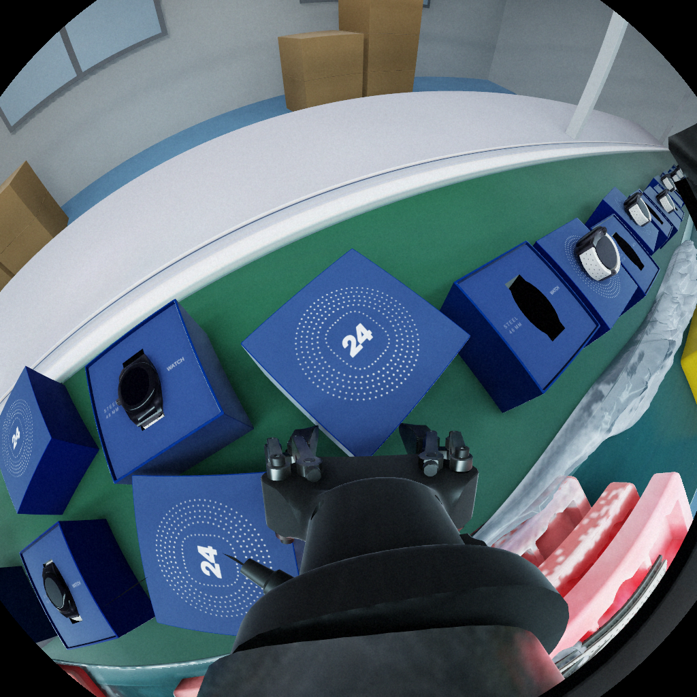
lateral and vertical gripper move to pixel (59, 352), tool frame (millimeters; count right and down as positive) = (-428, -57)
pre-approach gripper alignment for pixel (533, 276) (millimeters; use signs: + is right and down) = (176, -135)
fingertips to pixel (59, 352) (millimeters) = 437
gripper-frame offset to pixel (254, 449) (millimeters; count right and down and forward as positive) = (-95, 31, 28)
